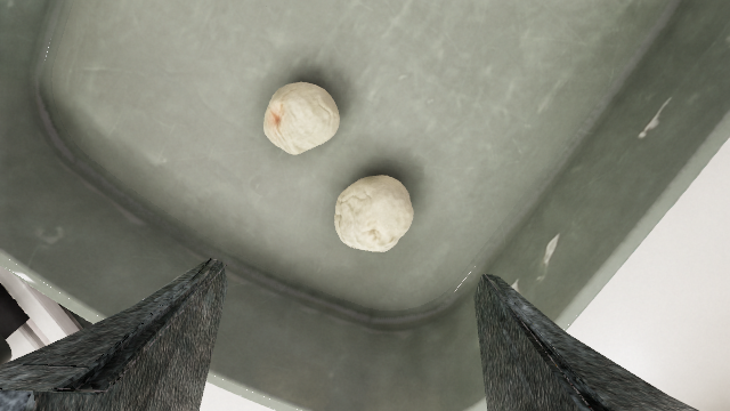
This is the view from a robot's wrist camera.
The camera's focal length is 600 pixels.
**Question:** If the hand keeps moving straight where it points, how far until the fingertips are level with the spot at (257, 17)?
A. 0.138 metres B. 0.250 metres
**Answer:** A. 0.138 metres

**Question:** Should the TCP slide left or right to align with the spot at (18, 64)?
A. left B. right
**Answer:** A. left

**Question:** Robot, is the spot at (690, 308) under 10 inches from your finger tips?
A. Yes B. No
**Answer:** A. Yes

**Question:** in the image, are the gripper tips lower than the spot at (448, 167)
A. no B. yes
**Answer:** B. yes

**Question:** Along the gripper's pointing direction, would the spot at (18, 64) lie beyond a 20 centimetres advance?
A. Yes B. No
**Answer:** B. No

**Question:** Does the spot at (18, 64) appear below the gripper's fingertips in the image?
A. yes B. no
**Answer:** B. no

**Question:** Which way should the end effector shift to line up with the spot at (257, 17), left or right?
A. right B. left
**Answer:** B. left

